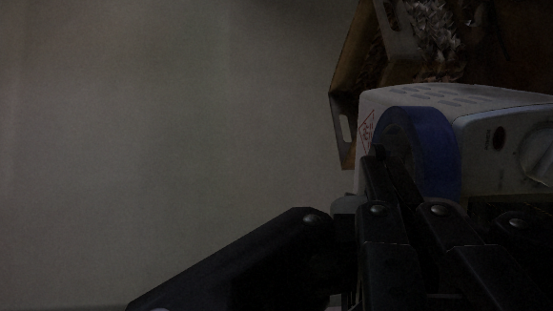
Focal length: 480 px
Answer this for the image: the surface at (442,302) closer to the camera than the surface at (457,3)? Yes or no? yes
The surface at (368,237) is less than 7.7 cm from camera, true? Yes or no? no
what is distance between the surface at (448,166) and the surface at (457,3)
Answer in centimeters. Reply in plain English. In the real scene, the surface at (448,166) and the surface at (457,3) are separated by 48.6 cm, point to point.
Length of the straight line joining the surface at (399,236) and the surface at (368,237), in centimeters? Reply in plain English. The 3D distance between the surface at (399,236) and the surface at (368,237) comes to 0.8 cm.
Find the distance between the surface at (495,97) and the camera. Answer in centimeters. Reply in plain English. The range from the camera to the surface at (495,97) is 39.0 cm.
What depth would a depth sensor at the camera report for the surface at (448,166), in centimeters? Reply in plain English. The distance from the camera to the surface at (448,166) comes out to 32.2 cm.
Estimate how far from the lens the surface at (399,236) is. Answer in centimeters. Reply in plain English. The z-distance from the camera to the surface at (399,236) is 11.5 cm.
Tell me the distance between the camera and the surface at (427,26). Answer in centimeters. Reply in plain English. Along the camera's viewing axis, the surface at (427,26) is 70.5 cm out.
